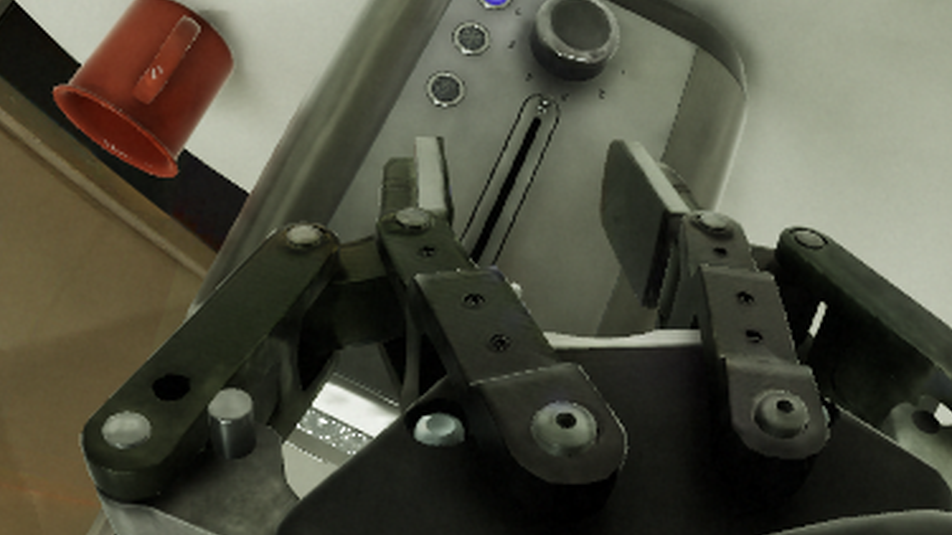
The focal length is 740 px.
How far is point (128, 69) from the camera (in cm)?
39.9
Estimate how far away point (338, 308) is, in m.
0.119
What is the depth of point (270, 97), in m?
0.485
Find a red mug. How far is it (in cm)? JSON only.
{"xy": [145, 97], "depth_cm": 39.1}
